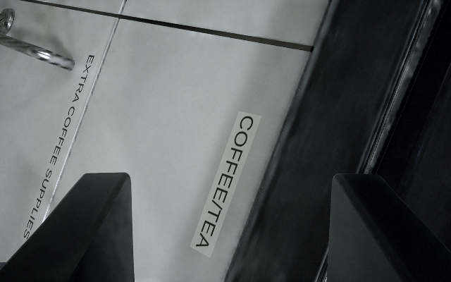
| pixel (390, 21) L/R of the gripper | right |
| side shift to align with pixel (163, 148) | 0.032 m left |
| TCP approach offset of pixel (163, 148) | 0.170 m |
| pixel (233, 82) up/down from approach axis (gripper frame) | 0.005 m up |
| depth reading for pixel (390, 21) | 0.172 m |
